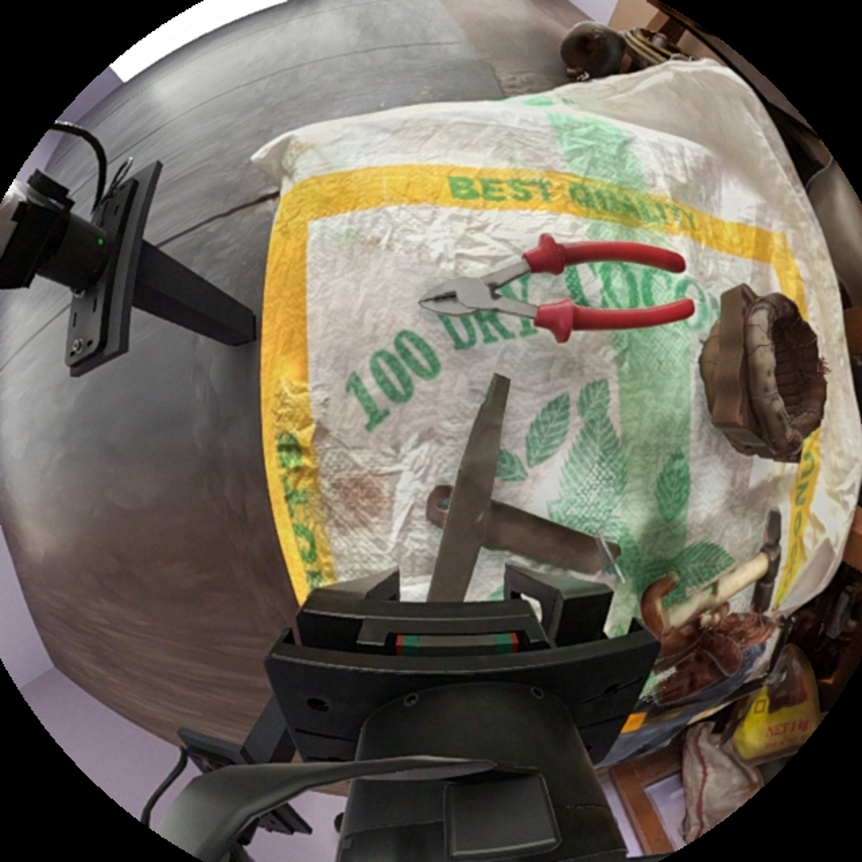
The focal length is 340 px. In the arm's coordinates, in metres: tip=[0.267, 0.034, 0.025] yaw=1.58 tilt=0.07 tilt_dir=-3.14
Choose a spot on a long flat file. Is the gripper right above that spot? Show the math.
Long flat file: at (461, 559)
Going straight down, the gripper lands at: (448, 557)
Gap right in the image ~ 0.008 m
Gap up in the image ~ -0.001 m
Image right, in the arm's axes = (cos(yaw), sin(yaw)) = (cos(1.58), sin(1.58)) = (-0.009, 1.000)
Image up, in the arm's axes = (-sin(yaw), cos(yaw)) = (-1.000, -0.009)
Move = gap right * image right + gap up * image up = 0.008 * (-0.009, 1.000) + (-0.001) * (-1.000, -0.009) = (0.001, 0.008) m
New position = tip + move = (0.267, 0.034) + (0.001, 0.008) = (0.268, 0.042) m
Length of the move = sqrt(0.001**2 + 0.008**2) = 0.008 m
Lined up (within 0.02 m)? 0.008 < 0.02, so yes
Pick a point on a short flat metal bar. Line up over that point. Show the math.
Short flat metal bar: at (507, 523)
Going straight down, the gripper lands at: (448, 557)
Gap right in the image ~ 0.036 m
Gap up in the image ~ 0.020 m
Image right, in the arm's axes = (cos(yaw), sin(yaw)) = (cos(1.58), sin(1.58)) = (-0.009, 1.000)
Image up, in the arm's axes = (-sin(yaw), cos(yaw)) = (-1.000, -0.009)
Move = gap right * image right + gap up * image up = 0.036 * (-0.009, 1.000) + 0.020 * (-1.000, -0.009) = (-0.020, 0.036) m
New position = tip + move = (0.267, 0.034) + (-0.020, 0.036) = (0.247, 0.070) m
Length of the move = sqrt((-0.020)**2 + 0.036**2) = 0.041 m
Already lined up (within 0.02 m)? 0.041 >= 0.02, so no
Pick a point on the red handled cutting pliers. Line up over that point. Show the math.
Red handled cutting pliers: at (565, 317)
Going straight down, the gripper lands at: (448, 557)
Gap right in the image ~ 0.067 m
Gap up in the image ~ 0.140 m
Image right, in the arm's axes = (cos(yaw), sin(yaw)) = (cos(1.58), sin(1.58)) = (-0.009, 1.000)
Image up, in the arm's axes = (-sin(yaw), cos(yaw)) = (-1.000, -0.009)
Move = gap right * image right + gap up * image up = 0.067 * (-0.009, 1.000) + 0.140 * (-1.000, -0.009) = (-0.141, 0.066) m
New position = tip + move = (0.267, 0.034) + (-0.141, 0.066) = (0.126, 0.100) m
Length of the move = sqrt((-0.141)**2 + 0.066**2) = 0.156 m
Already lined up (within 0.02 m)? 0.156 >= 0.02, so no
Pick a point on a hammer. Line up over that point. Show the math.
Hammer: at (749, 571)
Going straight down, the gripper lands at: (448, 557)
Gap right in the image ~ 0.273 m
Gap up in the image ~ -0.051 m
Image right, in the arm's axes = (cos(yaw), sin(yaw)) = (cos(1.58), sin(1.58)) = (-0.009, 1.000)
Image up, in the arm's axes = (-sin(yaw), cos(yaw)) = (-1.000, -0.009)
Move = gap right * image right + gap up * image up = 0.273 * (-0.009, 1.000) + (-0.051) * (-1.000, -0.009) = (0.049, 0.273) m
New position = tip + move = (0.267, 0.034) + (0.049, 0.273) = (0.316, 0.307) m
Length of the move = sqrt(0.049**2 + 0.273**2) = 0.277 m
Already lined up (within 0.02 m)? 0.277 >= 0.02, so no
